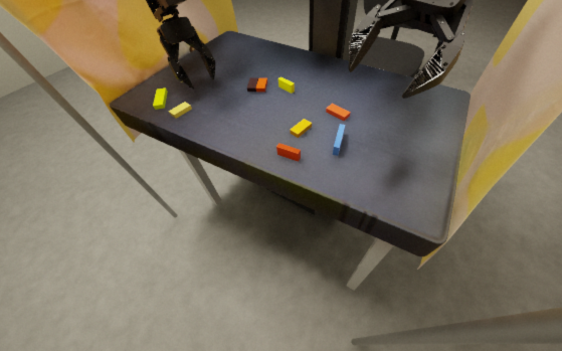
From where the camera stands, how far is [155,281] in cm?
113.9

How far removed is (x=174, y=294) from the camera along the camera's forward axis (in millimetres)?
1093

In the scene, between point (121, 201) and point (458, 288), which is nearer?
point (458, 288)

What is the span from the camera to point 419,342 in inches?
14.45

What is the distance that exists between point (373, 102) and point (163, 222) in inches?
49.25

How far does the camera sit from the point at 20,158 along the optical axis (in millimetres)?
1769

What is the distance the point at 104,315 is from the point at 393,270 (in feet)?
4.454

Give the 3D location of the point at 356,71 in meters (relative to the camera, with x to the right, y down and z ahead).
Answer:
(0.260, -0.350, 0.774)

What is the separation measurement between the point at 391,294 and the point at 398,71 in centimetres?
113.2

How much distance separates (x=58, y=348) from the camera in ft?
3.305

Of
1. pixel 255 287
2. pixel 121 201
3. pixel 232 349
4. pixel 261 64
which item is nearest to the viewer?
pixel 261 64

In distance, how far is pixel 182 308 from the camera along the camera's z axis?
1052mm

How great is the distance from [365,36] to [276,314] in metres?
1.062

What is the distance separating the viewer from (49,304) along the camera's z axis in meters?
1.123

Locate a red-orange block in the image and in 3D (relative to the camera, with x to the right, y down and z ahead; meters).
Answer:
(296, 153), at (0.038, -0.050, 0.533)

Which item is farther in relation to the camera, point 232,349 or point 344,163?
point 232,349

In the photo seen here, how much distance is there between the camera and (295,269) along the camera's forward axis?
1.107 m

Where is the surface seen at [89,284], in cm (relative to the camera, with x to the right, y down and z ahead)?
(-93.0, 53.6, 116.2)
